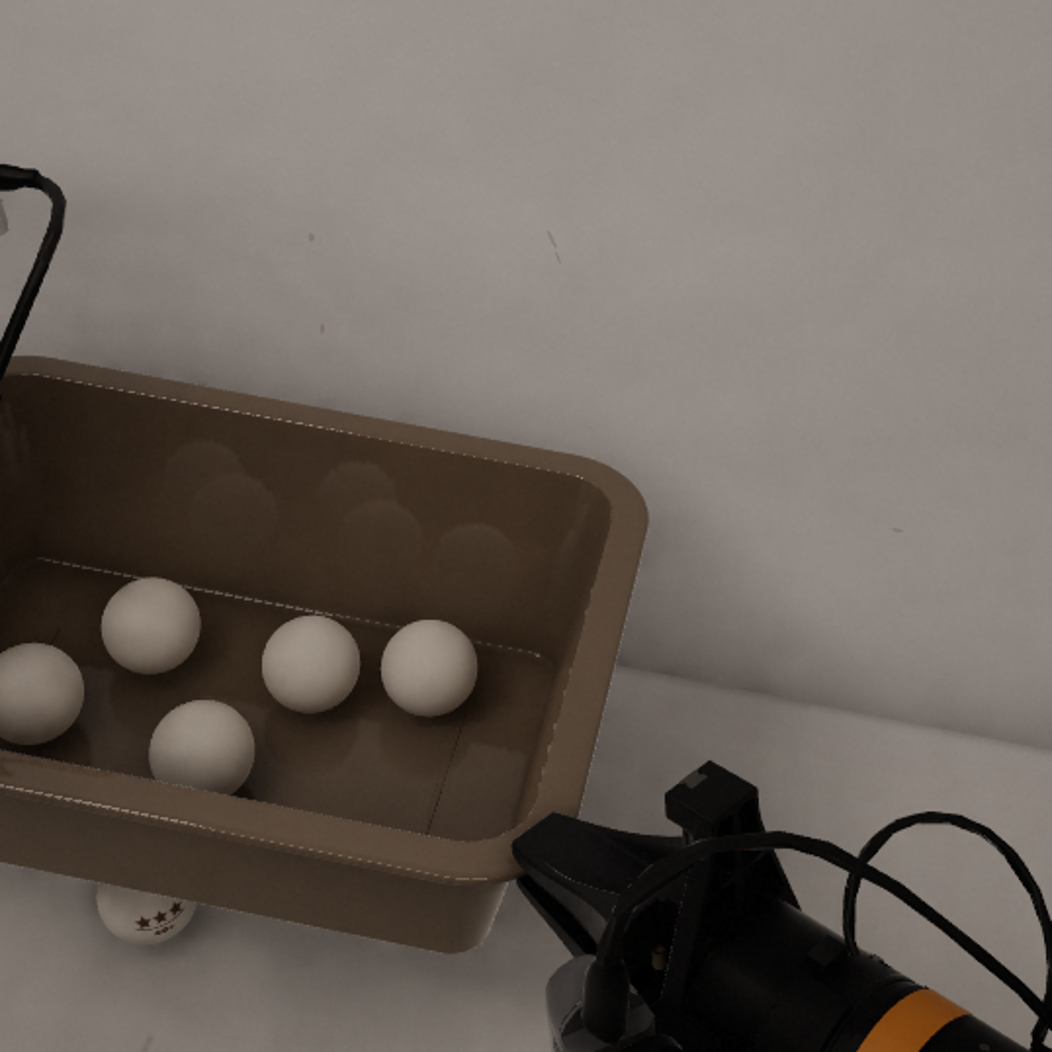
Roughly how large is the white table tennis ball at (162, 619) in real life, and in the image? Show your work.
True size ≈ 4.0 cm
Edges: (105, 648), (195, 603)
Size in pixels = √((195 − 105)² + (648 − 603)²) = 101 px
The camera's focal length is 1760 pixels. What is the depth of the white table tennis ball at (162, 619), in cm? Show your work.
Distance from the camera = focal length × true size / size in pixels = 1760 × 4.0 / 101 = 69.7 cm
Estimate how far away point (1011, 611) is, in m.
0.83
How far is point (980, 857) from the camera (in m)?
0.81
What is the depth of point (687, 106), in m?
0.70
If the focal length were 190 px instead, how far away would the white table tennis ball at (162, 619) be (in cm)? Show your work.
Distance from the camera = focal length × true size / size in pixels = 190 × 4.0 / 101 = 7.5 cm
